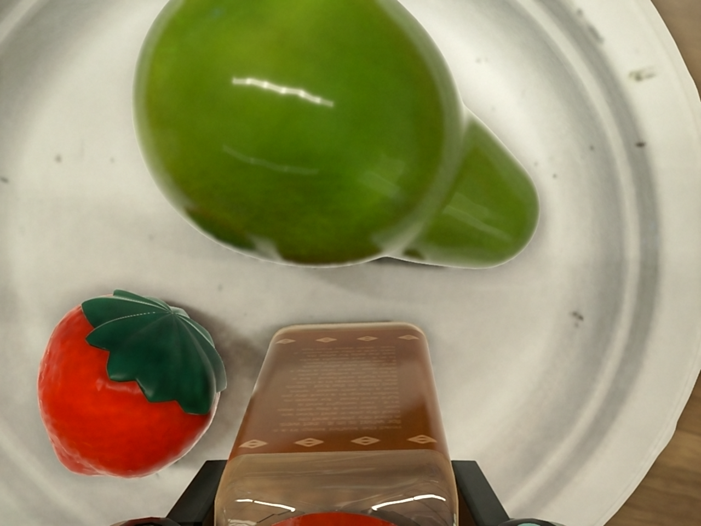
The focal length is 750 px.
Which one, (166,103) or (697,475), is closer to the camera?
(166,103)

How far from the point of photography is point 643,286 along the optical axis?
0.189 meters

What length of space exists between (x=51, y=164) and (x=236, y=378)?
0.252ft

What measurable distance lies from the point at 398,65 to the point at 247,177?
1.38 inches

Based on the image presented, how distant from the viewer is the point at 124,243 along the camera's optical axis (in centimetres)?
20.4

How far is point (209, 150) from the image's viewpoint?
13.4 centimetres

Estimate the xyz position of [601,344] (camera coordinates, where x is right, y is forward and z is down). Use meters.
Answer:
(0.067, 0.198, 0.022)

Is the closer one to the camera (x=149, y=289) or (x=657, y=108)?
(x=657, y=108)

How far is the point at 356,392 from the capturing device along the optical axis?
15.8cm

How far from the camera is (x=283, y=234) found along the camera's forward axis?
0.144 meters

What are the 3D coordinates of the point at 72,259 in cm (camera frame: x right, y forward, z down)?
(-7.6, 20.5, -0.1)

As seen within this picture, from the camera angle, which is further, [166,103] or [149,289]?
[149,289]

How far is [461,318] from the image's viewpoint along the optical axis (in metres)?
0.208

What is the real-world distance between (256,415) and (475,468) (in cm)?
4.6

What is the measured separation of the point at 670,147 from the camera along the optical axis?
17.6 cm

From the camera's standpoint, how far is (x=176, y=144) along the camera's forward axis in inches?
5.39

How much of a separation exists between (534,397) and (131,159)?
0.129 meters
